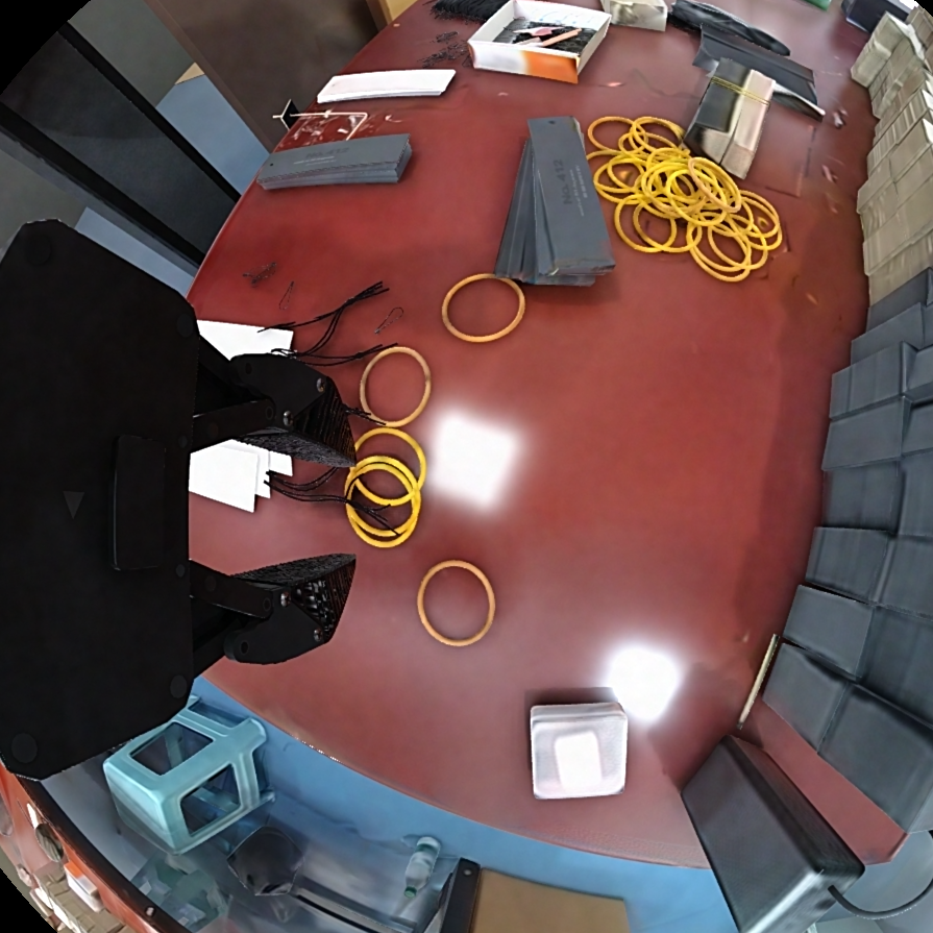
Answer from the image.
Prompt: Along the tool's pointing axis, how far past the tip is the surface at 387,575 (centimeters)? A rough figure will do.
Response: For the fingertips to be even with the surface at 387,575, the arm must advance 5 cm.

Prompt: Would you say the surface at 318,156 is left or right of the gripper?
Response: With respect to the fingers, the surface at 318,156 is located on the left.

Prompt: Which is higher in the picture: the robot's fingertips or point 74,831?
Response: In the picture, the robot's fingertips appear higher than point 74,831.

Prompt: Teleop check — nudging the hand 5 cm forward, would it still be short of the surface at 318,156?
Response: nope

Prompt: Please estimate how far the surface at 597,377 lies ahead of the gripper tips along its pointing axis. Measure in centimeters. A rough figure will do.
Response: Along where the gripper points, the separation between its tips and the surface at 597,377 is 5 cm.

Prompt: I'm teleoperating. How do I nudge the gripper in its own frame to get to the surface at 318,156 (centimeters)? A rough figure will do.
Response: The hand-frame displacement from the fingertips to the surface at 318,156 is 7 cm left, 26 cm up and 3 cm forward.

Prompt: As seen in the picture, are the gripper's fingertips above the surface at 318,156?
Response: Nope.

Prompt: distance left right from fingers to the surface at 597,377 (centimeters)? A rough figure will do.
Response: Seen from the wrist camera, the surface at 597,377 is offset from the fingertips by 12 cm right.

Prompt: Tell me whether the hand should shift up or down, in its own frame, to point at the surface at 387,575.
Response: In the tool frame, the vertical direction toward the surface at 387,575 is down.

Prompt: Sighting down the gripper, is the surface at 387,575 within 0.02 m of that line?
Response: nope

